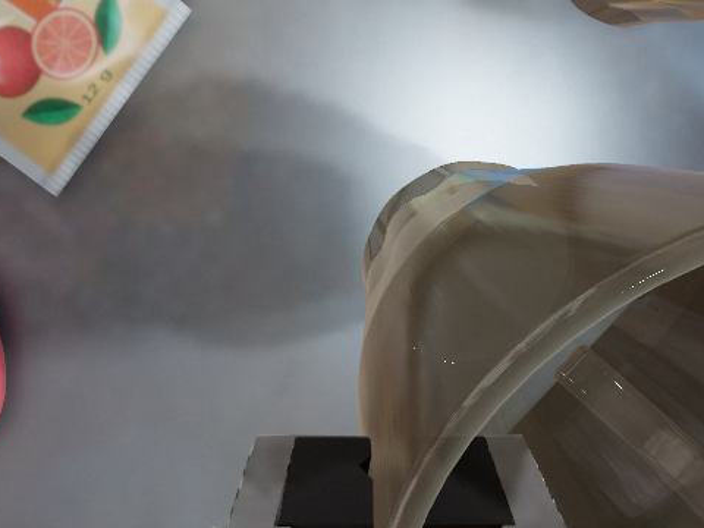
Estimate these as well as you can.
Point (679, 167) has a depth from the camera of 7.8 inches.
The estimated depth of point (326, 112) from the camera is 7.1 inches.
The camera is separated from point (81, 401) by 7.9 inches.
Point (266, 277) has a depth from the camera of 7.7 inches.
In camera coordinates, point (279, 156) has a depth of 7.2 inches.
The photo places point (91, 247) at a depth of 7.3 inches.
Point (635, 141) sits 7.6 inches from the camera.
